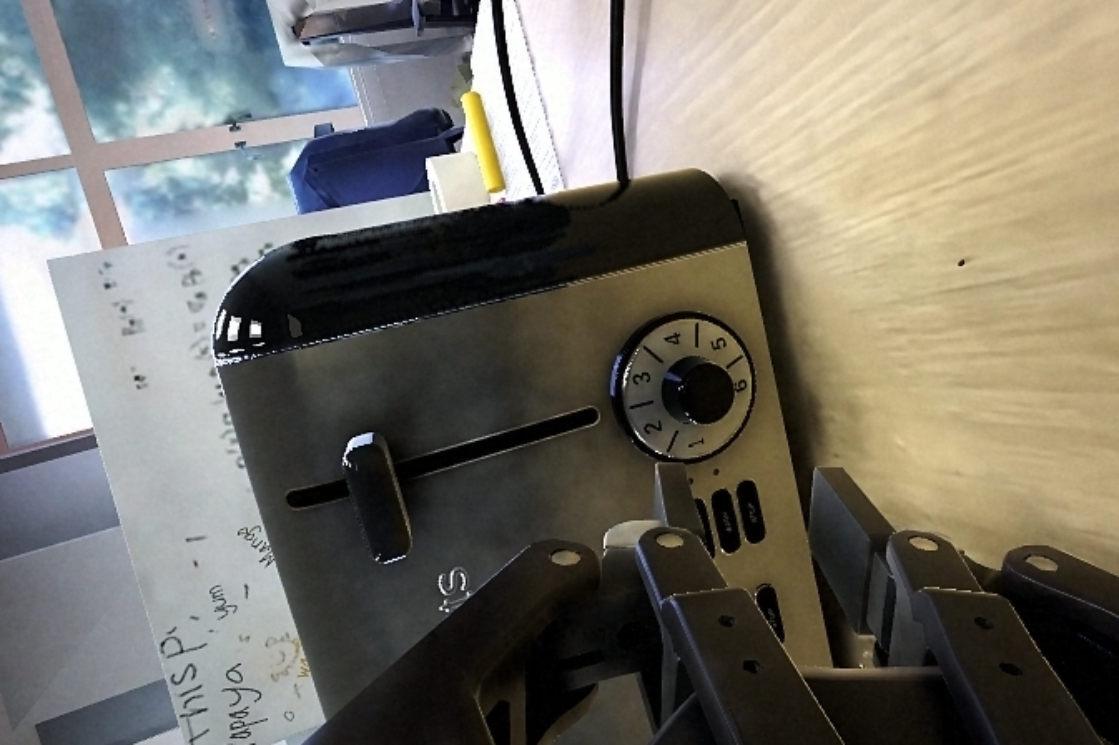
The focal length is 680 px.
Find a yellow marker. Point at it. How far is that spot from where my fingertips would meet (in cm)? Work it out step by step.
Where the fingertips would meet: at (747, 500), depth ~ 16.7 cm
Yellow marker: at (478, 125), depth ~ 65.1 cm
Ahead = object depth - fingertip depth = 65.1 - 16.7 = 48.4 cm
Right of the fingertips ~ -18.1 cm
Down from the fingertips ~ -25.6 cm
Straight-line distance = sqrt(ahead**2 + right**2 + down**2) = sqrt(48.4**2 + (-18.1)**2 + (-25.6)**2) = 57.7 cm
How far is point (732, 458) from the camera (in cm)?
23.8
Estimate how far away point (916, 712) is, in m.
0.085
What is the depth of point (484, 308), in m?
0.207
